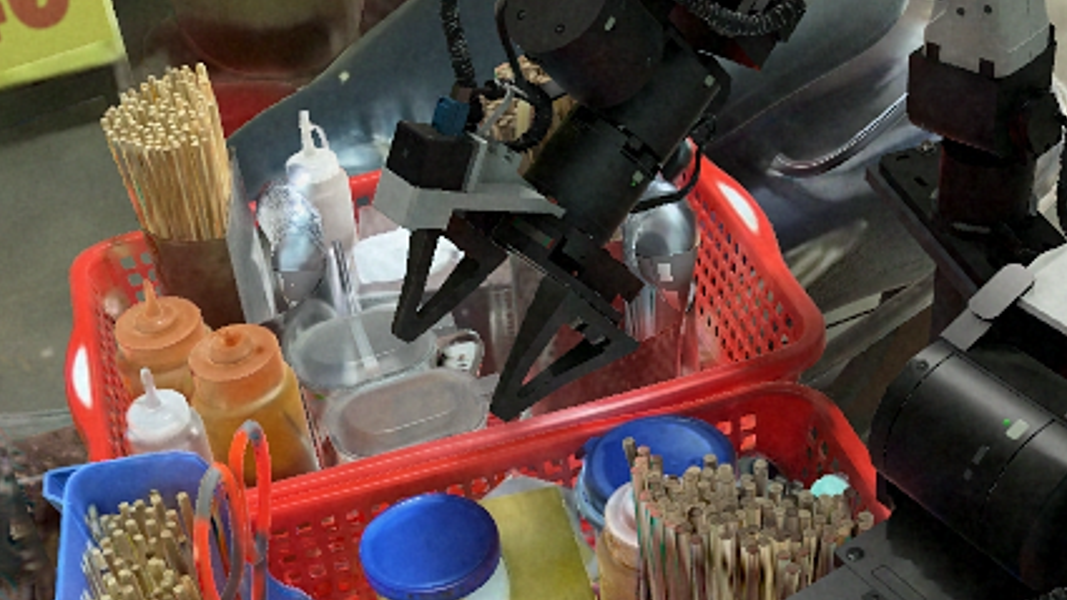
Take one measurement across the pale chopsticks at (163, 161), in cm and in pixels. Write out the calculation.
Actual size ~ 11.0 cm
Edges: (155, 78), (172, 237)
Size in pixels = sqrt((172 - 155)**2 + (237 - 78)**2) = 160 px
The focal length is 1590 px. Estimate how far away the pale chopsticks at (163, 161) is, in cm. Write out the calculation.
Depth = focal length * actual size / size in pixels = 1590 * 11.0 / 160 = 109.3 cm
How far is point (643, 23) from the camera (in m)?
0.762
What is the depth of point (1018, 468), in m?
0.468
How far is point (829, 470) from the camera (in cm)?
93.0
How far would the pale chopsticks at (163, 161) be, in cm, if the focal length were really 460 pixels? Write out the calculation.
Depth = focal length * actual size / size in pixels = 460 * 11.0 / 160 = 31.6 cm
